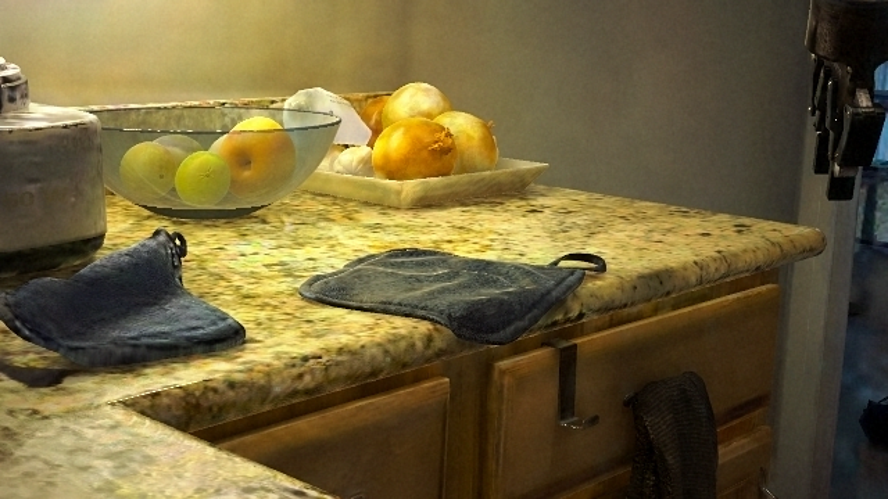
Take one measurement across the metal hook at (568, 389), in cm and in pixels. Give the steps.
True size ~ 8.2 cm
Edge pixels: (553, 339), (581, 431)
Apparent size = sqrt((581 - 553)**2 + (431 - 339)**2) = 96 px
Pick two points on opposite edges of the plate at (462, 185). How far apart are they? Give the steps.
True size ~ 28.1 cm
Edge pixels: (315, 191), (538, 176)
Apparent size = sqrt((538 - 315)**2 + (191 - 176)**2) = 224 px
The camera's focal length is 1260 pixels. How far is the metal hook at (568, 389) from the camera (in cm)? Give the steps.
Depth = focal length * true size / apparent size = 1260 * 8.2 / 96 = 107.6 cm
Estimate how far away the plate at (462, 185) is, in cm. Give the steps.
Depth = focal length * true size / apparent size = 1260 * 28.1 / 224 = 158.1 cm
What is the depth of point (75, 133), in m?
1.02
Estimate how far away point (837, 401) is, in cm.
288.3
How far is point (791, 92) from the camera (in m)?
2.68
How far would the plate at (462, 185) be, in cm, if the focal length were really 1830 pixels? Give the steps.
Depth = focal length * true size / apparent size = 1830 * 28.1 / 224 = 229.6 cm
